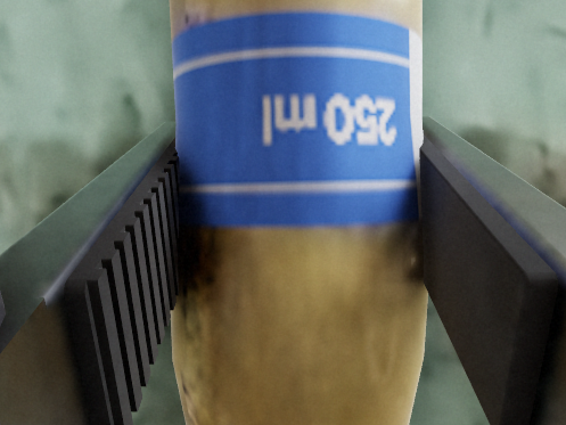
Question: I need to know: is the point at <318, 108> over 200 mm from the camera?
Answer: no

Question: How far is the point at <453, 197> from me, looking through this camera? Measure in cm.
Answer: roughly 6.9 cm

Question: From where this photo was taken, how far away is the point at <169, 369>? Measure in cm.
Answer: roughly 12.5 cm

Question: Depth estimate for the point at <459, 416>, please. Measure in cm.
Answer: roughly 12.5 cm

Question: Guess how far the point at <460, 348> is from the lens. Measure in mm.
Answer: roughly 67 mm

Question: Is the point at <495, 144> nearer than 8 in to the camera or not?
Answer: yes

